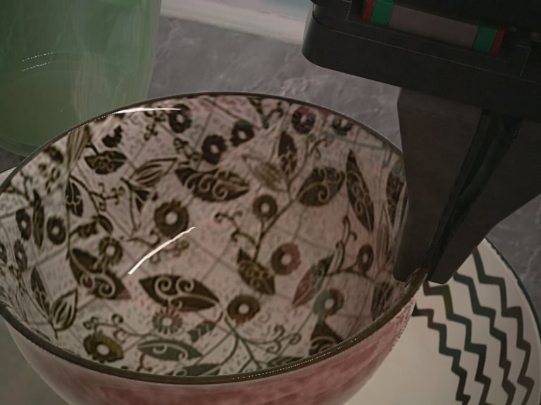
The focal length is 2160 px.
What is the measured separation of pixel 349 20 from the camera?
46.5 centimetres

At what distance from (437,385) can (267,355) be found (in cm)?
8.5

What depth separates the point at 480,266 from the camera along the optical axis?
2.154 feet

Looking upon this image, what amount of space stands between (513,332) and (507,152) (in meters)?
0.159

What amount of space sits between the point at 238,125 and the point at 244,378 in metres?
0.110

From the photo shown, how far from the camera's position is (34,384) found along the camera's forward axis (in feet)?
2.162

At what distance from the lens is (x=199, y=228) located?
0.603m

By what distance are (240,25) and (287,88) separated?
0.045 m

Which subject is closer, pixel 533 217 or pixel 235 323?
pixel 235 323

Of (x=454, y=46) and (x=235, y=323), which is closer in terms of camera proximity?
(x=454, y=46)

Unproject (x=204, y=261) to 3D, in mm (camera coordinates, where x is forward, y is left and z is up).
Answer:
(601, 18, -16)

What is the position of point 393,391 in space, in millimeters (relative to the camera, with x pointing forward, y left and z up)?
(654, -37, -57)

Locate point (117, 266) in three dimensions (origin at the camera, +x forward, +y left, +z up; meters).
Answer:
(0.595, 0.042, -0.018)

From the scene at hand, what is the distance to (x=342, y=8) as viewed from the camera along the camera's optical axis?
46.3 centimetres

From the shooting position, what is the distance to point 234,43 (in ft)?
2.685

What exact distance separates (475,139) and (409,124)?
0.015 m

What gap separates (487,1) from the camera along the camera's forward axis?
1.507ft

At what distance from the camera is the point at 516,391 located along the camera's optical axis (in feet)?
2.031

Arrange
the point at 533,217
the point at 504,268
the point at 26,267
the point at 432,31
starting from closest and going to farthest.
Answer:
the point at 432,31
the point at 26,267
the point at 504,268
the point at 533,217

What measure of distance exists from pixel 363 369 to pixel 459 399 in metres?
0.116

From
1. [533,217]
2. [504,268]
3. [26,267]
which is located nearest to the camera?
[26,267]

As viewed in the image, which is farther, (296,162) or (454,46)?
(296,162)

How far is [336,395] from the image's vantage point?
20.79 inches
